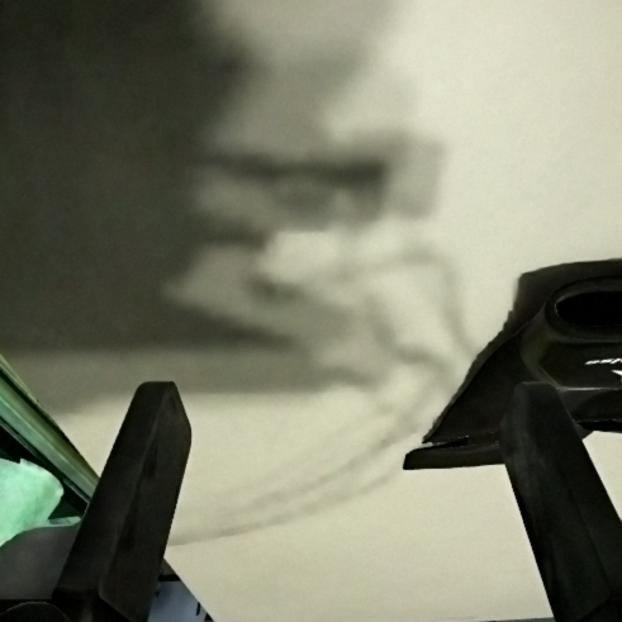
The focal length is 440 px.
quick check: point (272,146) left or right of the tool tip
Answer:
Left.
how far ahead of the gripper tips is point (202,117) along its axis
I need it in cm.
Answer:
Approximately 8.7 cm.
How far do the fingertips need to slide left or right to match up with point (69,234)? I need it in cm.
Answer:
Left: 10.5 cm.
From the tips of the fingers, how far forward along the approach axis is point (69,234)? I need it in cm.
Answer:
Approximately 8.5 cm.
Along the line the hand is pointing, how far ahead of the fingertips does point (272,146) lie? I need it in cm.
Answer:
Approximately 8.8 cm.
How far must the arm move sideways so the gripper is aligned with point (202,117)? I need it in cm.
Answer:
Left: 4.5 cm.
